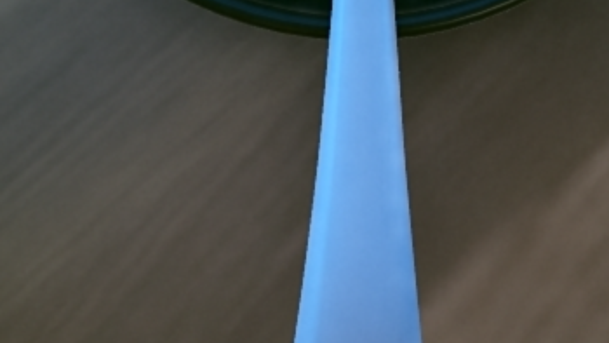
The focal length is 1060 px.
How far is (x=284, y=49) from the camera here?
0.222 meters

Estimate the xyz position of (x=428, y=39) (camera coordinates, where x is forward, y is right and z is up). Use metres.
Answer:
(0.219, 0.026, 0.027)

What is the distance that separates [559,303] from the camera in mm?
214

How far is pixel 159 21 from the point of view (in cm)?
22.5

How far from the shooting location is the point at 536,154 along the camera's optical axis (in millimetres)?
216

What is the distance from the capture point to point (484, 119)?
0.217m

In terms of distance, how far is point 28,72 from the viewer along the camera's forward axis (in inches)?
8.94

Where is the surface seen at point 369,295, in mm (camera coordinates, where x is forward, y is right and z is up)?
(145, 9, -17)

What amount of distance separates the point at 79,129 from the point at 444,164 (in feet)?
0.247

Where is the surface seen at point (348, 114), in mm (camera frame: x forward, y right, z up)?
(164, 7, 9)

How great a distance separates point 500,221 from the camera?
216 millimetres

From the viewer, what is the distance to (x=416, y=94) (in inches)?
8.61

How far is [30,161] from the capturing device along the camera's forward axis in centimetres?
22.6
